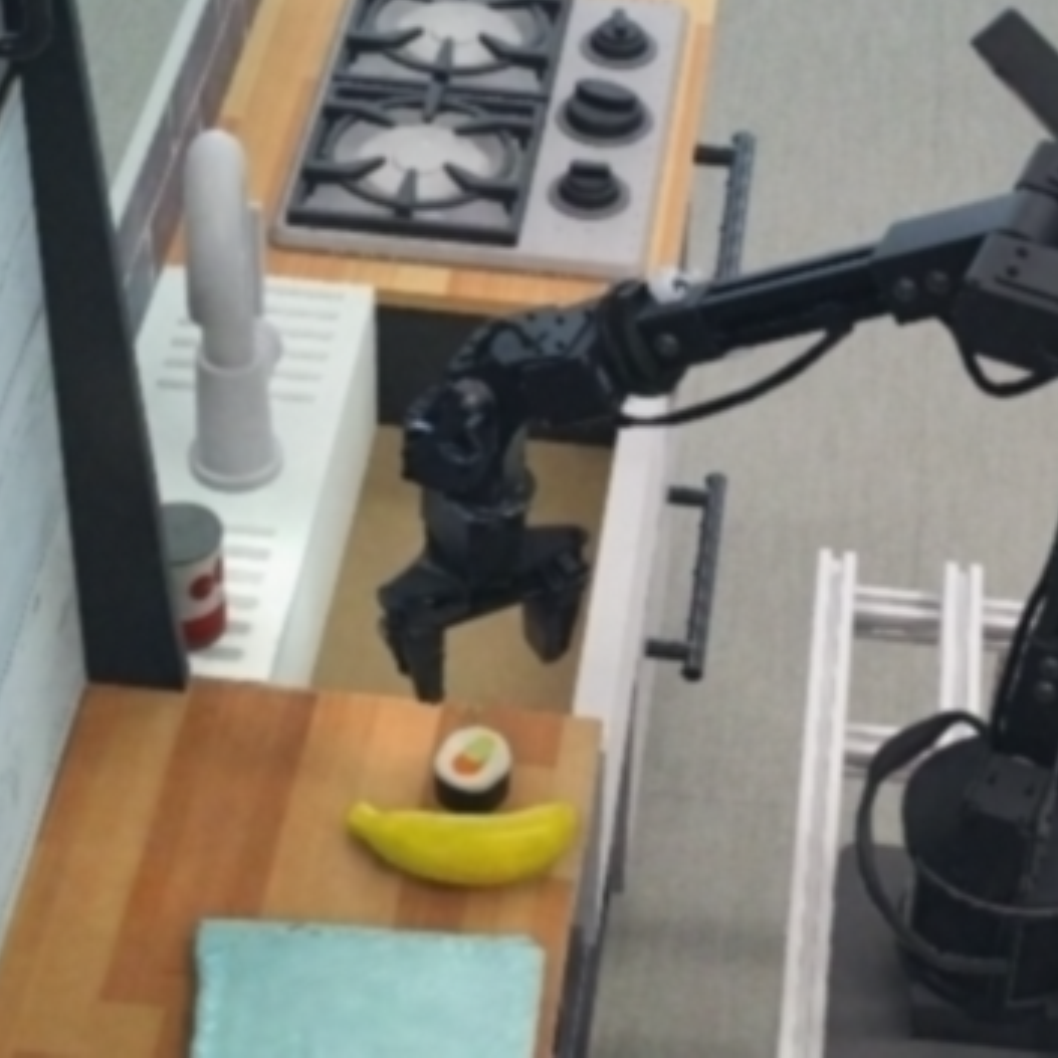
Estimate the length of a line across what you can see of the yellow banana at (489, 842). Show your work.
Physical size ≈ 8.8 cm
Edge pixels: (374, 844), (569, 841)
Apparent size = √((569 − 374)² + (844 − 841)²) = 195 px
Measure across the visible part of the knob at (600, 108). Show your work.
Physical size ≈ 4.5 cm
Edge pixels: (566, 108), (642, 108)
Apparent size = 642 − 566 = 76 px
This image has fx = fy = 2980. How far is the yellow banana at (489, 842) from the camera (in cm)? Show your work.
Distance = focal length × physical size ÷ apparent size = 2980 × 8.8 ÷ 195 = 134.5 cm
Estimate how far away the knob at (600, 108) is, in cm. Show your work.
Distance = focal length × physical size ÷ apparent size = 2980 × 4.5 ÷ 76 = 176.4 cm
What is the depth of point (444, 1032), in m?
1.271
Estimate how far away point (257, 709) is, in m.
1.421
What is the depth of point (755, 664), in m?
2.219
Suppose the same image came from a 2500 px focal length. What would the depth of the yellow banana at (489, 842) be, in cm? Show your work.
Distance = focal length × physical size ÷ apparent size = 2500 × 8.8 ÷ 195 = 112.8 cm
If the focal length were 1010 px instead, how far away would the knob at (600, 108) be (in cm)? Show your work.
Distance = focal length × physical size ÷ apparent size = 1010 × 4.5 ÷ 76 = 59.8 cm
